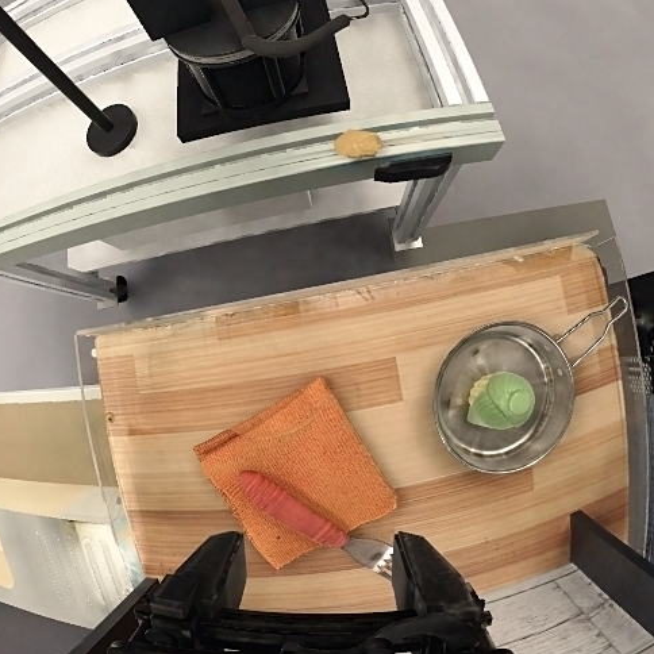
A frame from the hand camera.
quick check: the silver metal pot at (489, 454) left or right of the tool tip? Right.
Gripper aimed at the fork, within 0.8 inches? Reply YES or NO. NO.
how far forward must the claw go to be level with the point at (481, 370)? 4.9 inches.
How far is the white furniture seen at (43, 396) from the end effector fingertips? 14.5 inches.
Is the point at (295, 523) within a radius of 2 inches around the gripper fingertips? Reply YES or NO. NO.
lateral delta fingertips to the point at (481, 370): 4.1 inches right.
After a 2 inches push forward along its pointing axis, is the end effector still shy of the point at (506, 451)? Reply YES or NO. YES.
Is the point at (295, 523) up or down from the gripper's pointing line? Down.
